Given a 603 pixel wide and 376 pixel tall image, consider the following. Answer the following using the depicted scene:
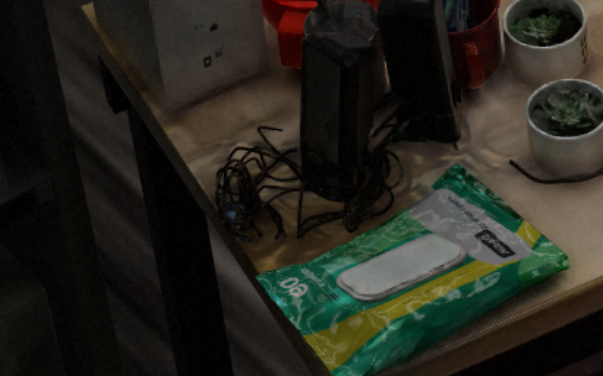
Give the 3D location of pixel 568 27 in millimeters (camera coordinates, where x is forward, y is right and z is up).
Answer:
(3595, 256, 155)

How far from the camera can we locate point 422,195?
138.24 inches

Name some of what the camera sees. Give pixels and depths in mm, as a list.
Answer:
- white succulent pot (568, 151): 3476 mm
- black speaker (322, 163): 3494 mm

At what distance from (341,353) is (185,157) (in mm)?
334

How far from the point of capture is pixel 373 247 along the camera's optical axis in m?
3.436

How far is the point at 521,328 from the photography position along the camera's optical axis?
11.174 ft

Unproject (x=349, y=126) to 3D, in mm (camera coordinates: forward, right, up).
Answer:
(3453, 44, 57)

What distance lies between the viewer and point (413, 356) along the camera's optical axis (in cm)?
335.4

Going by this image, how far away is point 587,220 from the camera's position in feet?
11.377

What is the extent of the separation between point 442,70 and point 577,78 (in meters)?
0.171

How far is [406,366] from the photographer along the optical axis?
3369 mm

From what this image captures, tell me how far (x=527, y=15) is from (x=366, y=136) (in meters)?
0.226

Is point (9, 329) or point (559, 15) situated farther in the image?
point (559, 15)

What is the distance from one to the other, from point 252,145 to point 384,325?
12.55 inches

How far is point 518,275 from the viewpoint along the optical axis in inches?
133.43

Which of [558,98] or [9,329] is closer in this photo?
[9,329]

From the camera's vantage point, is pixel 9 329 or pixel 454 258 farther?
pixel 454 258

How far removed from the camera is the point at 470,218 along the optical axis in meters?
3.457
